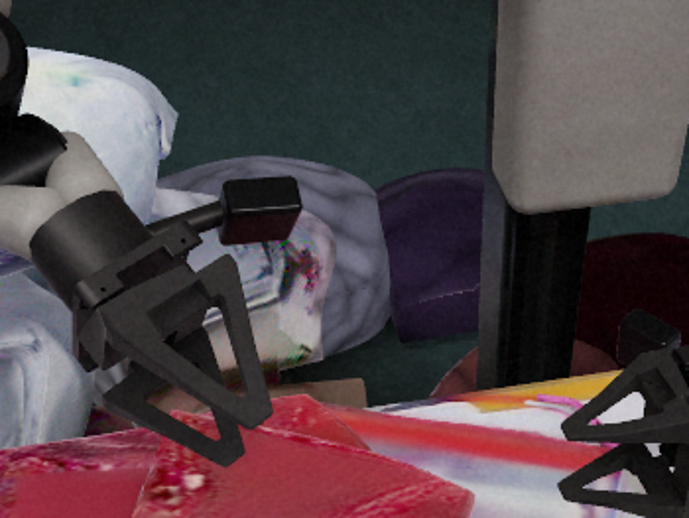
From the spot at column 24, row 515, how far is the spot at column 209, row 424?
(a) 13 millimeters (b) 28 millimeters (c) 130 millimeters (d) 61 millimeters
c

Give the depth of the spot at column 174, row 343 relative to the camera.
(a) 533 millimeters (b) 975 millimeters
a

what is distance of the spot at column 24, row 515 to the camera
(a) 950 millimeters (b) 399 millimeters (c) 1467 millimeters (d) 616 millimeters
d

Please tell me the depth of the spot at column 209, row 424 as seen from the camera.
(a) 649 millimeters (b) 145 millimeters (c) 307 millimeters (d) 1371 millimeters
a

